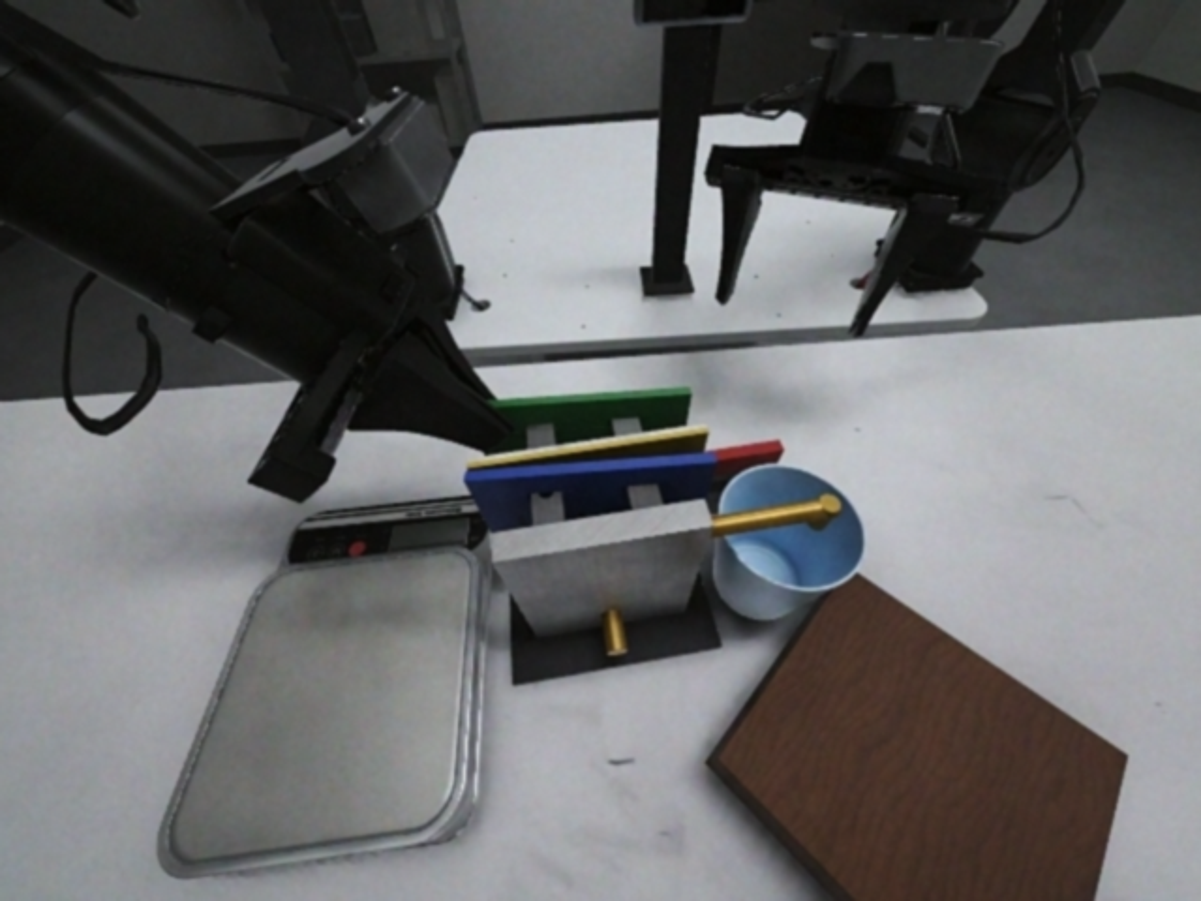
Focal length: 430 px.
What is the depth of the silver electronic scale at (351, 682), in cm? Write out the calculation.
True size ≈ 19.7 cm
Edge pixels: (315, 861), (335, 510)
Apparent size = √((335 − 315)² + (861 − 510)²) = 352 px
Depth = focal length × true size ÷ apparent size = 430 × 19.7 ÷ 352 = 24.1 cm
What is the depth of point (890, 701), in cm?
21.2
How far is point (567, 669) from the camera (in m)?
0.262
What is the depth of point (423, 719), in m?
0.223
